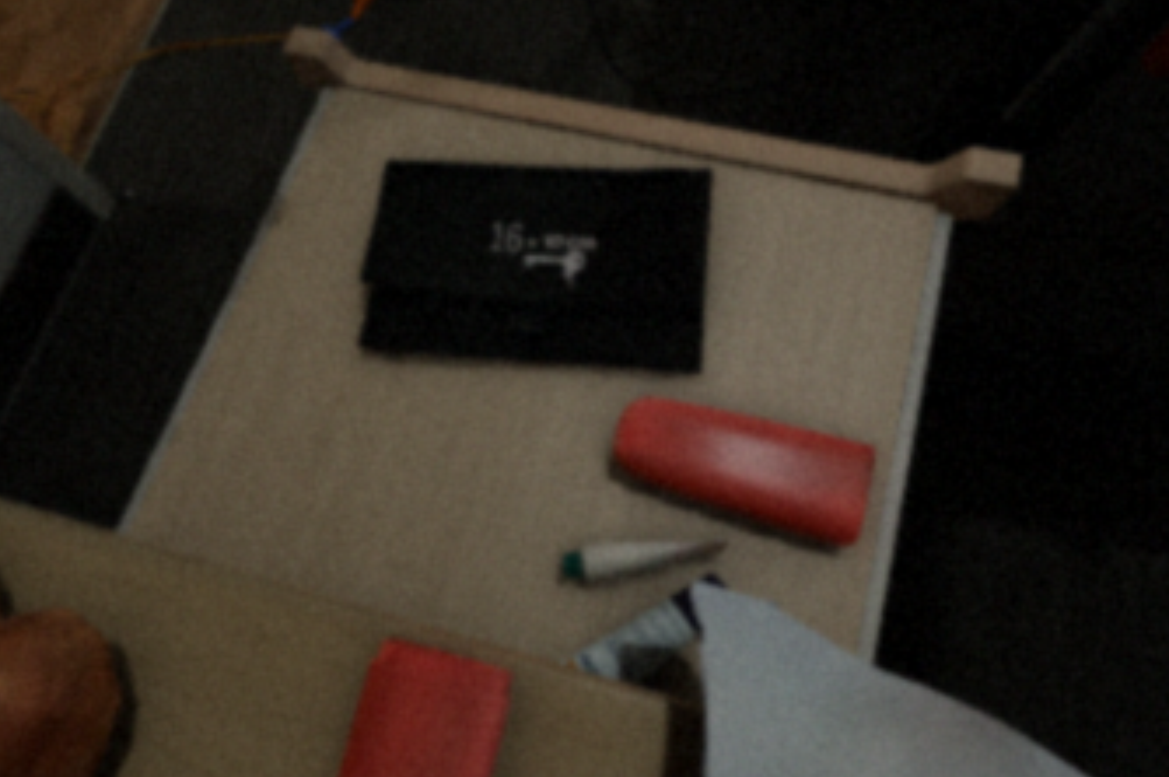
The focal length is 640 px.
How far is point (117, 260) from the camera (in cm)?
118.7
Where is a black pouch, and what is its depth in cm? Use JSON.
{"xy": [439, 274], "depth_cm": 31.7}
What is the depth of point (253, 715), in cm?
20.9
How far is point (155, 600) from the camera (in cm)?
22.2
